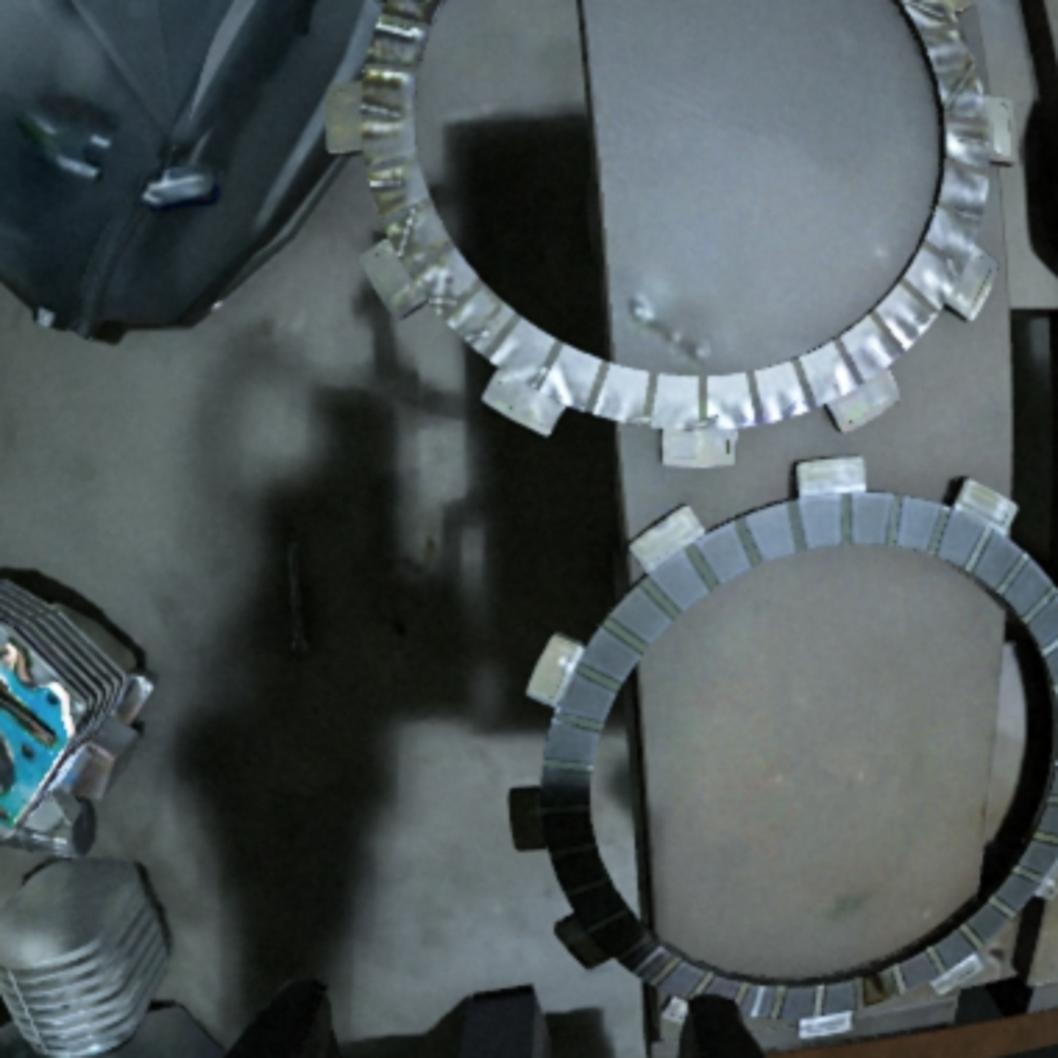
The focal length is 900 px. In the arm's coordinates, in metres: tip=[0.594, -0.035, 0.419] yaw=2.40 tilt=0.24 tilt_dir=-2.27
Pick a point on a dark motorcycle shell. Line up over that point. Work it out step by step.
Dark motorcycle shell: at (154, 76)
Going straight down, the gripper lands at: (545, 515)
Offset right in the image ≈ -0.156 m
Offset up in the image ≈ 0.193 m
Image right, in the arm's axes = (cos(yaw), sin(yaw)) = (cos(2.40), sin(2.40)) = (-0.737, 0.675)
Image up, in the arm's axes = (-sin(yaw), cos(yaw)) = (-0.675, -0.737)
Move = offset right * image right + offset up * image up = -0.156 * (-0.737, 0.675) + 0.193 * (-0.675, -0.737) = (-0.015, -0.248) m
New position = tip + move = (0.594, -0.035) + (-0.015, -0.248) = (0.579, -0.283) m
Length of the move = sqrt((-0.015)^2 + (-0.248)^2) = 0.248 m
Already lined up (within 0.02 m)? 0.248 >= 0.02, so no
